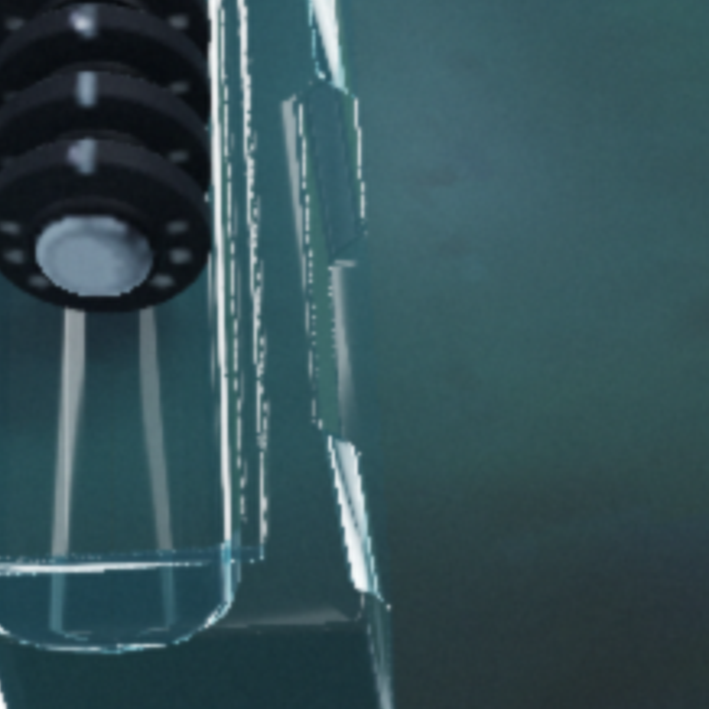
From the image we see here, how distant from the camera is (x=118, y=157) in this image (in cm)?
54.4

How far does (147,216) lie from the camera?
550 mm

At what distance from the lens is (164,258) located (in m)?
0.56

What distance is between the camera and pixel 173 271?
1.840 feet

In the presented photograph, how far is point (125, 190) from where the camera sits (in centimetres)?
54.6
